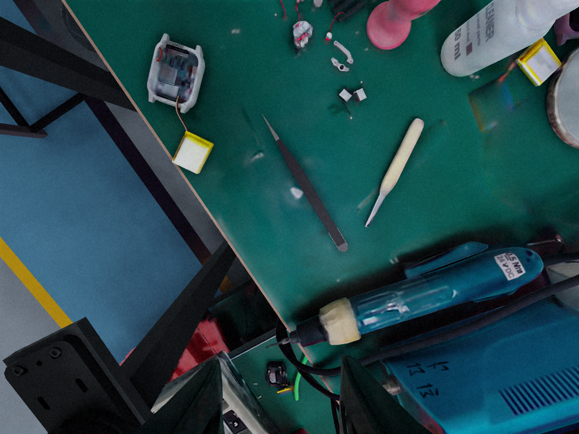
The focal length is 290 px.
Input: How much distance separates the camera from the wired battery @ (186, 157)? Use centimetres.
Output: approx. 23.4 centimetres
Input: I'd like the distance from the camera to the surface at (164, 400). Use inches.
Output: approx. 19.4 inches
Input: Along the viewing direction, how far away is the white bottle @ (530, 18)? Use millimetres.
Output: approx. 153 millimetres
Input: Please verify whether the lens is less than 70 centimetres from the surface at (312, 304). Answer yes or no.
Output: yes
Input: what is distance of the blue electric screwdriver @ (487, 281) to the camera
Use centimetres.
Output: approx. 22.4 centimetres
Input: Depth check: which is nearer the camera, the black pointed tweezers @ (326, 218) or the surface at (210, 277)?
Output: the black pointed tweezers @ (326, 218)
